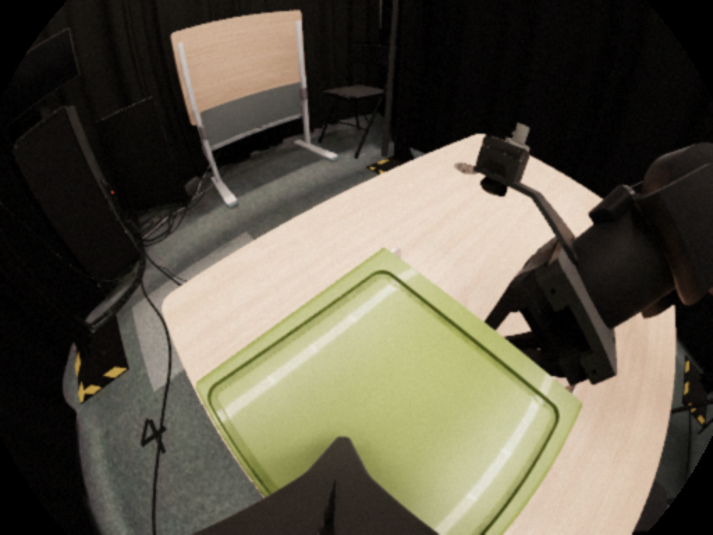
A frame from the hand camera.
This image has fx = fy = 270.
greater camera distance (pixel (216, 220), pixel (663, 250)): pixel (216, 220)
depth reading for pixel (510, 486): 7 cm
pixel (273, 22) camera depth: 113 cm
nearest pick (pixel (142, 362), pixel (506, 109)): pixel (142, 362)
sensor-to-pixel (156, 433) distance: 63 cm
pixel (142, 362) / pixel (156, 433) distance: 31 cm
